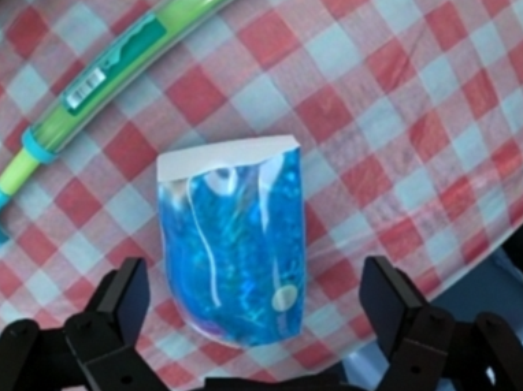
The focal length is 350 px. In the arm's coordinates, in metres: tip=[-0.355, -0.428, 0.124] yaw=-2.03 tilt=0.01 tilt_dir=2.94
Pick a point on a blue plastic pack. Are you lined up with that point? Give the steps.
Blue plastic pack: at (215, 197)
Spot straight below the gripper: (250, 220)
Gap right in the picture: about -0.019 m
Gap up in the picture: about 0.013 m
Picture right, in the arm's axes = (cos(yaw), sin(yaw)) = (cos(-2.03), sin(-2.03)) = (-0.443, -0.896)
Picture up, in the arm's axes = (-sin(yaw), cos(yaw)) = (0.896, -0.443)
Move = gap right * picture right + gap up * picture up = -0.019 * (-0.443, -0.896) + 0.013 * (0.896, -0.443) = (0.020, 0.011) m
Target = tip + move = (-0.355, -0.428) + (0.020, 0.011) = (-0.335, -0.417) m
Distance to move = sqrt(0.020^2 + 0.011^2) = 0.023 m
Lined up (within 0.02 m)? 0.023 >= 0.02, so no
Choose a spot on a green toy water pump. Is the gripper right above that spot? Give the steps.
Green toy water pump: at (78, 95)
Spot straight below the gripper: (250, 220)
Gap right in the picture: about -0.104 m
Gap up in the picture: about 0.069 m
Picture right, in the arm's axes = (cos(yaw), sin(yaw)) = (cos(-2.03), sin(-2.03)) = (-0.443, -0.896)
Picture up, in the arm's axes = (-sin(yaw), cos(yaw)) = (0.896, -0.443)
Move = gap right * picture right + gap up * picture up = -0.104 * (-0.443, -0.896) + 0.069 * (0.896, -0.443) = (0.108, 0.063) m
Target = tip + move = (-0.355, -0.428) + (0.108, 0.063) = (-0.247, -0.365) m
Distance to move = sqrt(0.108^2 + 0.063^2) = 0.125 m
Lined up (within 0.02 m)? 0.125 >= 0.02, so no
